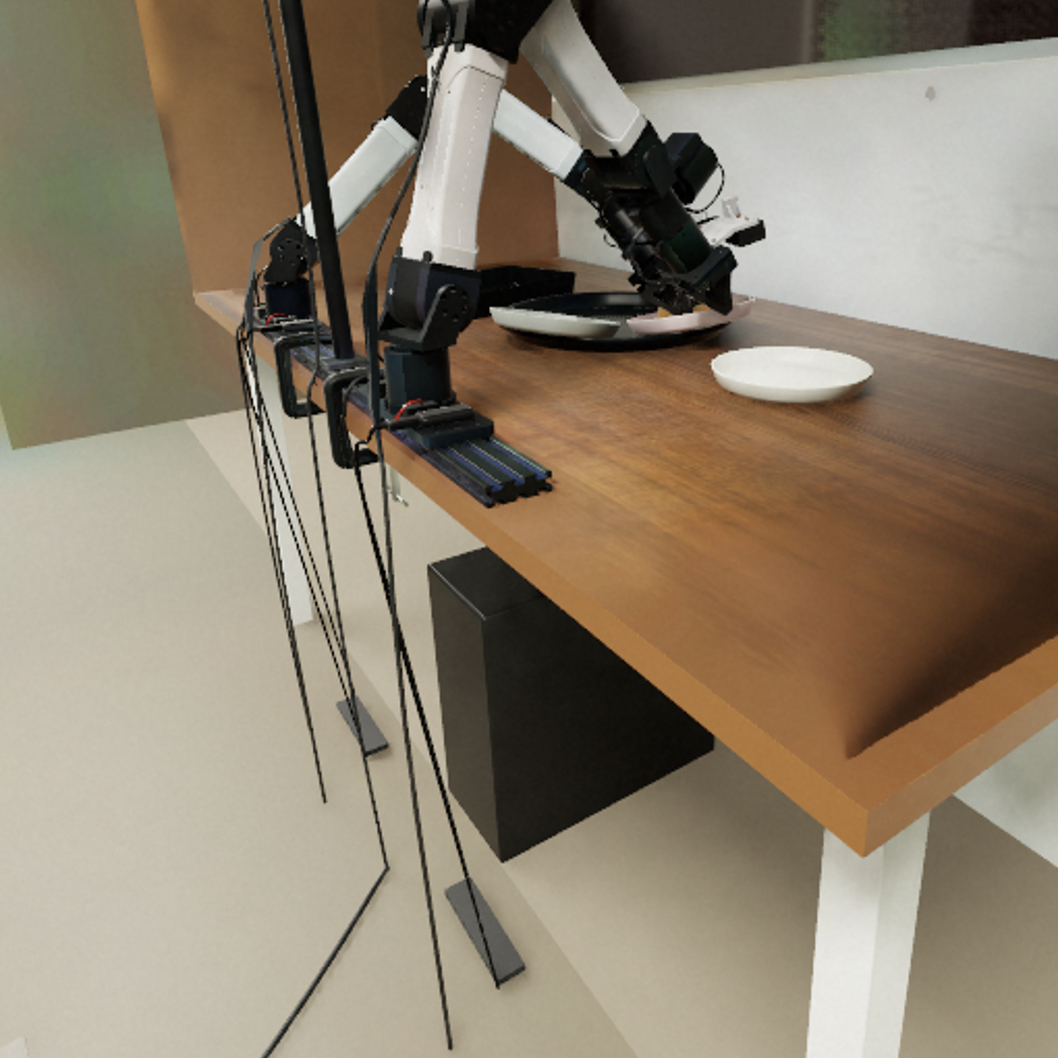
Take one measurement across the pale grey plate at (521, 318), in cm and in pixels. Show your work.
Actual span ≈ 17.0 cm
Opposite edges: (491, 316), (615, 331)
Span in the image = √((615 − 491)² + (331 − 316)²) = 125 px
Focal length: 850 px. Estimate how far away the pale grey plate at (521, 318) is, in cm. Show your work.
Distance from the camera = focal length × actual span / span in the image = 850 × 17.0 / 125 = 115.6 cm
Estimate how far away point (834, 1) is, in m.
1.31
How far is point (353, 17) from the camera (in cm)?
168.1
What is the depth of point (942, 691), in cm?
44.7
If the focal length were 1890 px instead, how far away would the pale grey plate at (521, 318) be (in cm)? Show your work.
Distance from the camera = focal length × actual span / span in the image = 1890 × 17.0 / 125 = 257.0 cm
